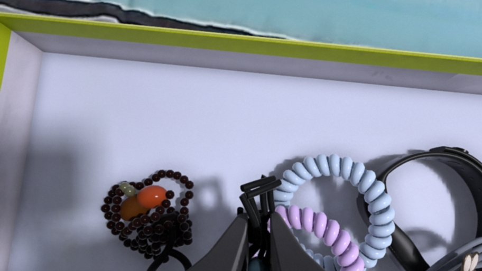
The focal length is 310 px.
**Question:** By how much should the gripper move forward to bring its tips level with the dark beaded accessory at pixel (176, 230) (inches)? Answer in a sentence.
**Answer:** Moving straight along its axis, the tool tip reaches the level of the dark beaded accessory at pixel (176, 230) after 0.5 inches.

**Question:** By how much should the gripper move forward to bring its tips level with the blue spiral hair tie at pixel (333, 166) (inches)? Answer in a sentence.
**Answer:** Moving straight along its axis, the tool tip reaches the level of the blue spiral hair tie at pixel (333, 166) after 0.8 inches.

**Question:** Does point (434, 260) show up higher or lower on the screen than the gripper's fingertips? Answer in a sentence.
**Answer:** Point (434, 260) is lower in the frame.

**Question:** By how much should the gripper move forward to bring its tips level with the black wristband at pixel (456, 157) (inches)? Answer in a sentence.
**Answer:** Moving straight along its axis, the tool tip reaches the level of the black wristband at pixel (456, 157) after 1.0 inches.

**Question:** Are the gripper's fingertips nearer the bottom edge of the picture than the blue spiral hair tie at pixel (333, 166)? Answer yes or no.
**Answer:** Yes.

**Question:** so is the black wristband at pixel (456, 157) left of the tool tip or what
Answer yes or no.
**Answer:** no

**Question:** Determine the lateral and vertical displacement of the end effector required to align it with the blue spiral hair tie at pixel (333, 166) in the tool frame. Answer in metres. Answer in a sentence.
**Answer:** The alignment correction needed for the blue spiral hair tie at pixel (333, 166) in gripper coordinates is 0.030 metres right and 0.014 metres up.

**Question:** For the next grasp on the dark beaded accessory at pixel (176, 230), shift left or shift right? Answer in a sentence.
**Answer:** Compared with the jaws, the dark beaded accessory at pixel (176, 230) is off to the left.

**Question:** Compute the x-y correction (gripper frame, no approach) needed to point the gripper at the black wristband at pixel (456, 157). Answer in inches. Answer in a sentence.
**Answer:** To line the gripper up with the black wristband at pixel (456, 157) in its own frame, it should move 3.3 inches right and 0.6 inches up.

